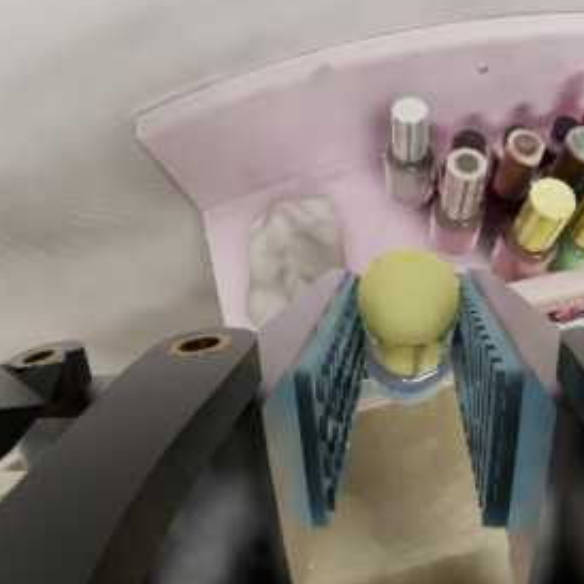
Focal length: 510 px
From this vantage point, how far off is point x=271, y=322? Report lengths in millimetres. 73
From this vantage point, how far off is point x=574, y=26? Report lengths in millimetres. 215
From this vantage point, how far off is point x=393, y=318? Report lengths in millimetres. 96
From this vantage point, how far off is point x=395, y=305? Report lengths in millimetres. 96
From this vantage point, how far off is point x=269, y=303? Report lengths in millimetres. 289
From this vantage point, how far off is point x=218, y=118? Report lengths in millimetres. 249
